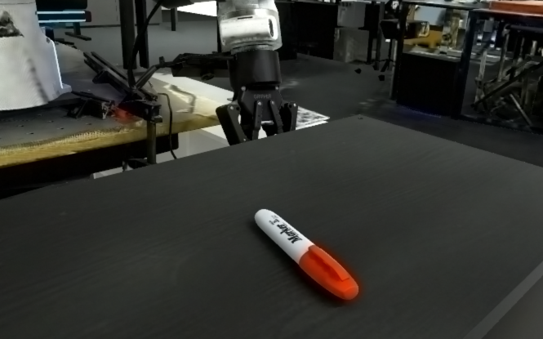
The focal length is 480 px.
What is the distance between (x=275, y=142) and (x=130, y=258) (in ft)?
1.00

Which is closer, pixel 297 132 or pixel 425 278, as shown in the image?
pixel 425 278

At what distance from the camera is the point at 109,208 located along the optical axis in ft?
1.50

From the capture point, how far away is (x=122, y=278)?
357 millimetres

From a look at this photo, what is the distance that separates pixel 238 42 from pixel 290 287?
0.40 metres

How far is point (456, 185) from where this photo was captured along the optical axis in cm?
52.1

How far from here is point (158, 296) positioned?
13.29 inches

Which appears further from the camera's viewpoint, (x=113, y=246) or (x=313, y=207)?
(x=313, y=207)

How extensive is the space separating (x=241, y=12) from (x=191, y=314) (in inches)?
17.79

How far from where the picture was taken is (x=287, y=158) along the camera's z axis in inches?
23.28

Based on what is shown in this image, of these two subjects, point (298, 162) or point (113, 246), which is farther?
point (298, 162)

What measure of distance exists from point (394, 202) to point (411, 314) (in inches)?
6.88

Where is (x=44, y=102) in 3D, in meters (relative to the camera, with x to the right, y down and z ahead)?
(-0.332, -0.099, 0.734)

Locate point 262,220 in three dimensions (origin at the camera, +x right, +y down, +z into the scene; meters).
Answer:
(-0.007, 0.044, 0.415)

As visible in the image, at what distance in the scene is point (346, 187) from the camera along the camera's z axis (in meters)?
0.51

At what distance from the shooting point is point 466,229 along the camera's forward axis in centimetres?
42.8

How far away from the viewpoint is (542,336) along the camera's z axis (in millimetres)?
477
